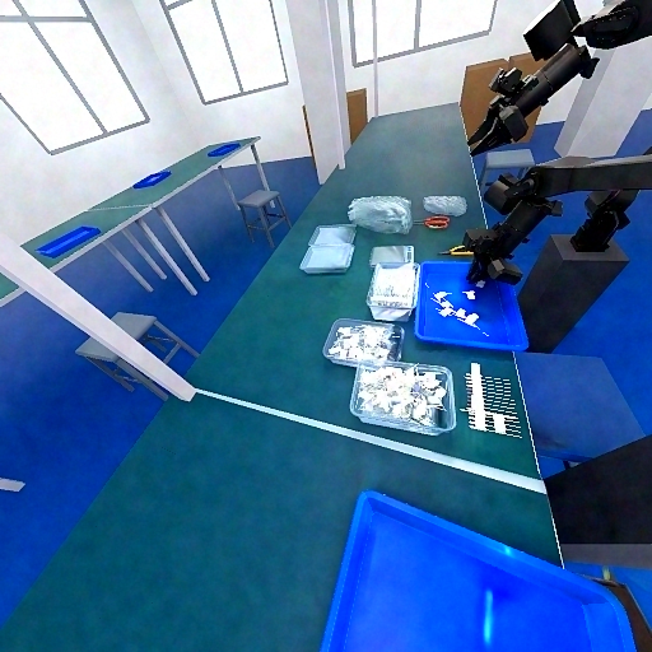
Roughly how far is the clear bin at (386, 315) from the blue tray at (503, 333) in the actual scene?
I get 266 mm.
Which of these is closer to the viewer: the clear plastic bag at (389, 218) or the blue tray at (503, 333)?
The closer one is the blue tray.
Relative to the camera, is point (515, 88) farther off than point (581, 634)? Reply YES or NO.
YES
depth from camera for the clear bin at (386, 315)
That's 631 mm.
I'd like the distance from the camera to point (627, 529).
422 mm, roughly.
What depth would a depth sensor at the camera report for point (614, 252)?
Point (614, 252) sits about 667 mm away.
